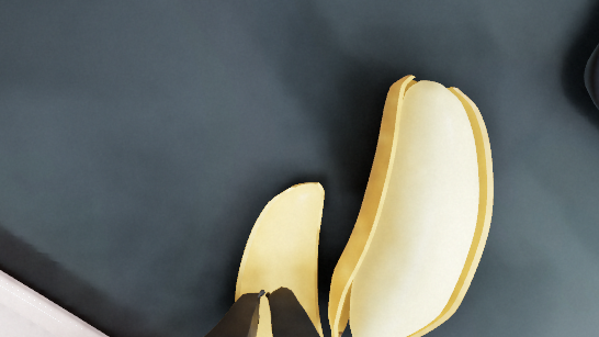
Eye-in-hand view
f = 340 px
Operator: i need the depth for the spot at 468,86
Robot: 12.4 centimetres.
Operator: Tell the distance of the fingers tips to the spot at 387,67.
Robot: 8.8 centimetres.
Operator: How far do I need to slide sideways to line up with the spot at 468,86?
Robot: Right by 7.4 centimetres.
